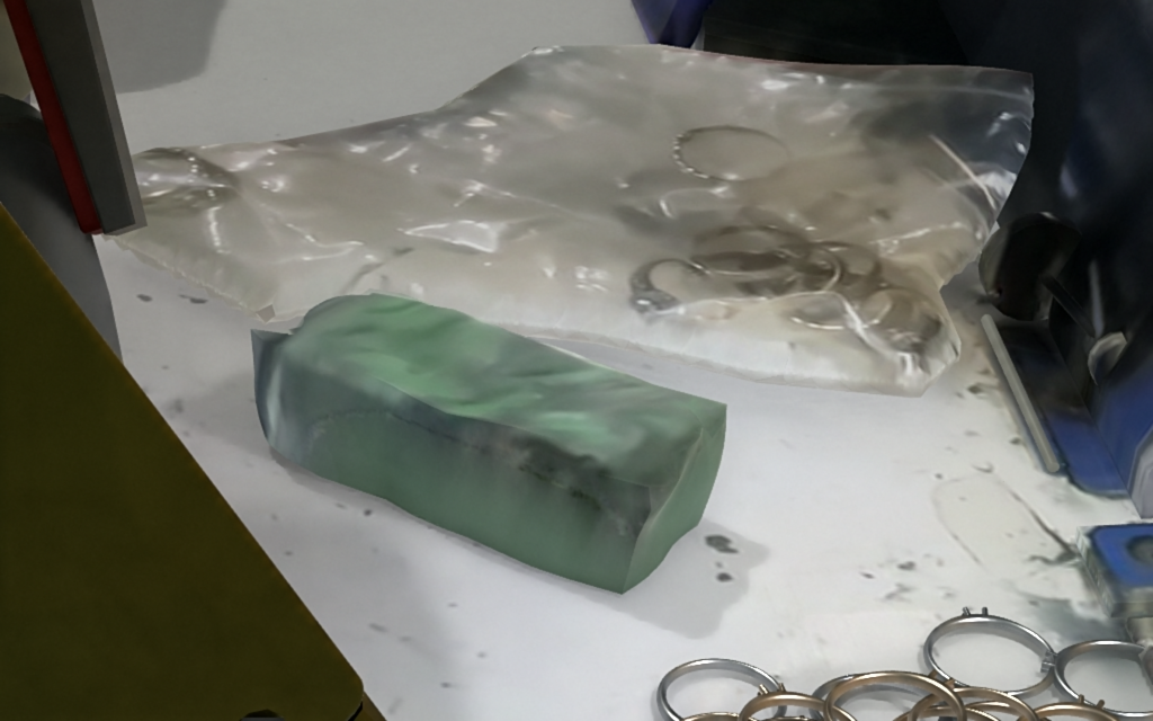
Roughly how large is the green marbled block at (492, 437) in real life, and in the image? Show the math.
Actual size: about 7.6 cm
Edge pixels: (253, 354), (703, 511)
Apparent size = sqrt((703 - 253)^2 + (511 - 354)^2) = 477 px
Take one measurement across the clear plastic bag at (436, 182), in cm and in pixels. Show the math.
Actual size: about 15.3 cm
Edge pixels: (136, 153), (988, 236)
Apparent size = sqrt((988 - 136)^2 + (236 - 153)^2) = 856 px
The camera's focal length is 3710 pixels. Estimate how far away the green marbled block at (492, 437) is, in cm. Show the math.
Depth = focal length * actual size / apparent size = 3710 * 7.6 / 477 = 59.1 cm
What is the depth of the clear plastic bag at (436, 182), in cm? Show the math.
Depth = focal length * actual size / apparent size = 3710 * 15.3 / 856 = 66.3 cm
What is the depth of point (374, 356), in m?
0.587
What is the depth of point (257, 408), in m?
0.598
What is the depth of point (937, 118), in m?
0.676
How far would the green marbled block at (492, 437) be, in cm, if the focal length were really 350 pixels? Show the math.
Depth = focal length * actual size / apparent size = 350 * 7.6 / 477 = 5.6 cm
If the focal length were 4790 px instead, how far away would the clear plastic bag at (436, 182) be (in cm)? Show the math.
Depth = focal length * actual size / apparent size = 4790 * 15.3 / 856 = 85.6 cm
